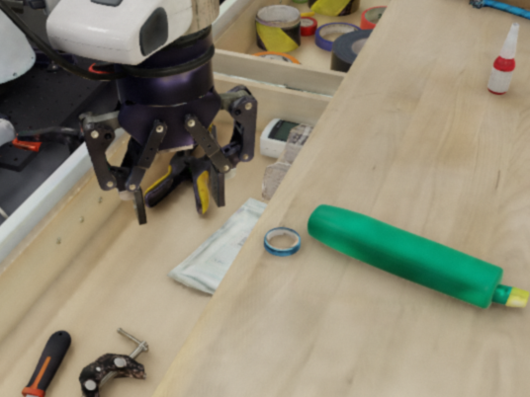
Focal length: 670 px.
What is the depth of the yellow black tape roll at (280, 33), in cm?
127.9
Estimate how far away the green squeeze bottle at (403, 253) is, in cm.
63.2
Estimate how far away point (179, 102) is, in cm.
49.3
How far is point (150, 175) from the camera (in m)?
1.007
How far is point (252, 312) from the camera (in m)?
0.614
